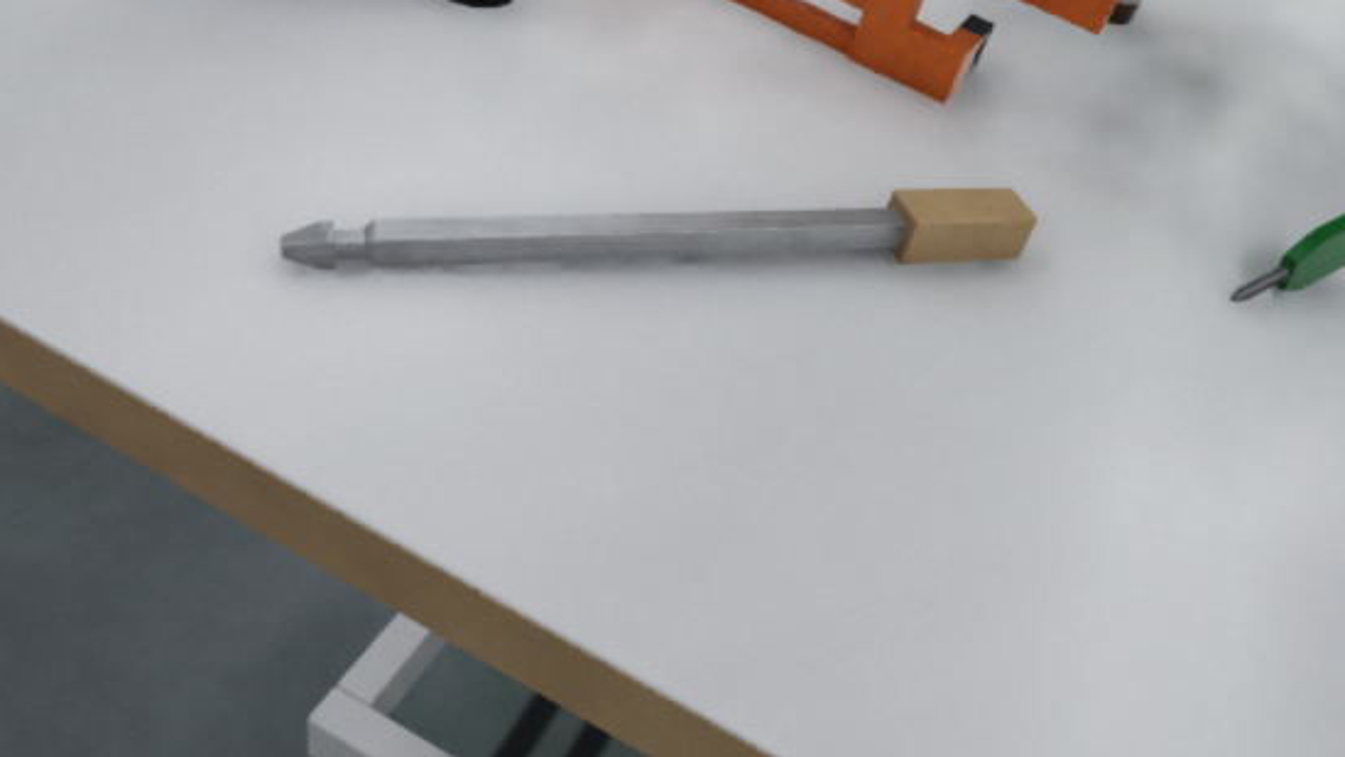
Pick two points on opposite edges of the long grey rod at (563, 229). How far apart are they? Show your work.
Real size ≈ 16.5 cm
Edges: (292, 232), (1033, 225)
Size in the image = √((1033 − 292)² + (232 − 225)²) = 741 px
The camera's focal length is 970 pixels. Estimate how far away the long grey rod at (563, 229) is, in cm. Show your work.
Depth = focal length × real size / size in the image = 970 × 16.5 / 741 = 21.6 cm
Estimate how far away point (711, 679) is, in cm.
14.1
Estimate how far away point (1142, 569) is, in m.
0.181
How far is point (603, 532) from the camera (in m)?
0.156
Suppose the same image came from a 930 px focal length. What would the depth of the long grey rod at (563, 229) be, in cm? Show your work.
Depth = focal length × real size / size in the image = 930 × 16.5 / 741 = 20.7 cm
